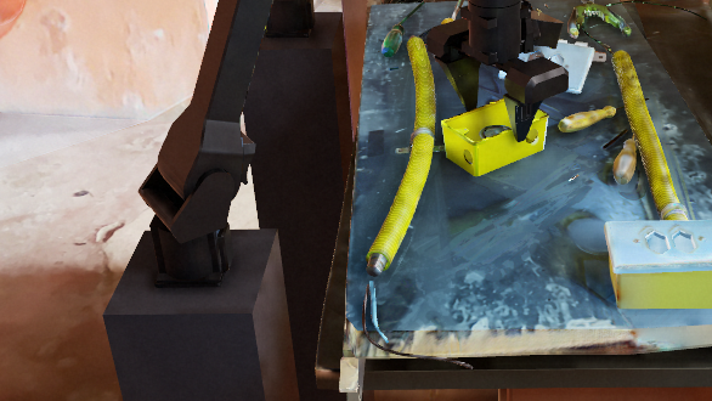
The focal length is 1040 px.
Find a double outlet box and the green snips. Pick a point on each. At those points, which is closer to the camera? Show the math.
Double outlet box: pixel (664, 265), depth: about 92.1 cm
Green snips: pixel (589, 6), depth: about 156.4 cm
Compare the depths: 92.1 < 156.4
Closer: double outlet box
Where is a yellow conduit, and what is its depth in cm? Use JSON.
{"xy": [376, 265], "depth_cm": 98.5}
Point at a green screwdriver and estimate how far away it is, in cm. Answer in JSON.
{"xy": [396, 32], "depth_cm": 147.4}
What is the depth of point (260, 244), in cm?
106.1
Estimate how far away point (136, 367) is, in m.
0.998
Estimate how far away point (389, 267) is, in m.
1.019
